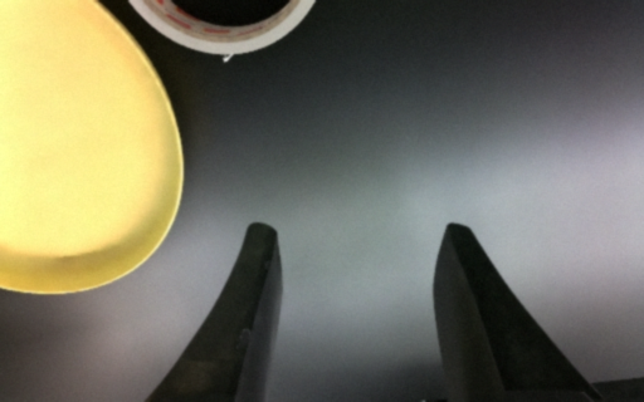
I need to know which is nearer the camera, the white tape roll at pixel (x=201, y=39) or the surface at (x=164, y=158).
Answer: The white tape roll at pixel (x=201, y=39)
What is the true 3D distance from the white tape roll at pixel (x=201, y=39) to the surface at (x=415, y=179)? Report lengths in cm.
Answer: Around 12.6 centimetres
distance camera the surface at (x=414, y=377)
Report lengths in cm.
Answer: Around 35.8 centimetres
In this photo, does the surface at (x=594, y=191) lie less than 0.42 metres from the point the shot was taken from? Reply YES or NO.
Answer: YES
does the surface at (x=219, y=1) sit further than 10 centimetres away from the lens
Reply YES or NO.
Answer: YES
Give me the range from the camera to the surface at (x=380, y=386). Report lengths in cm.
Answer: Around 36.4 centimetres
